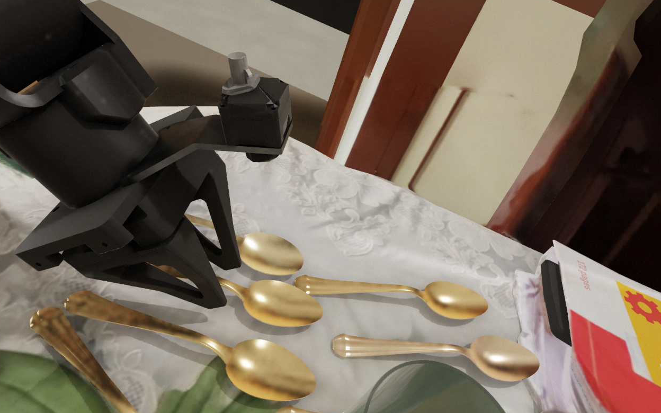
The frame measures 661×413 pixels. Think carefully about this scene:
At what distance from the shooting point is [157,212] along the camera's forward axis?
0.618ft

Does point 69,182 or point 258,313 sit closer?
point 69,182

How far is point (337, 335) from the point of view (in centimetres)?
28.1

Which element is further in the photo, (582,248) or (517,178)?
(582,248)

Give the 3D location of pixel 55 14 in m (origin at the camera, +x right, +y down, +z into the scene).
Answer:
(-0.117, -0.082, 0.174)

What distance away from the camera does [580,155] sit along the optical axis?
0.38 meters

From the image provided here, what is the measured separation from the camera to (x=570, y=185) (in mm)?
434

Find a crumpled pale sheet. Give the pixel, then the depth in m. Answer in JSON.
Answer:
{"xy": [526, 308], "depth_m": 0.352}

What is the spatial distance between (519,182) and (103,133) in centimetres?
38.7

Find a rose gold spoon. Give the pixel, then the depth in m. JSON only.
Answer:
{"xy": [489, 354], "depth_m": 0.307}

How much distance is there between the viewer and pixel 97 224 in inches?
6.65

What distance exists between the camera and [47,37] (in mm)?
172

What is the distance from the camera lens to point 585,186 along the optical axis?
0.43 m

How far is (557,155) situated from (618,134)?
0.07m

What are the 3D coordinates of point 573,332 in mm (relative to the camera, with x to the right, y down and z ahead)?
(179, 93, 301)

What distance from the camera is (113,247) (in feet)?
0.57

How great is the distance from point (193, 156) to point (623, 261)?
49.0cm

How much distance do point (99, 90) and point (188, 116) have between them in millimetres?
56

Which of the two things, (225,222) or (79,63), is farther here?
(225,222)
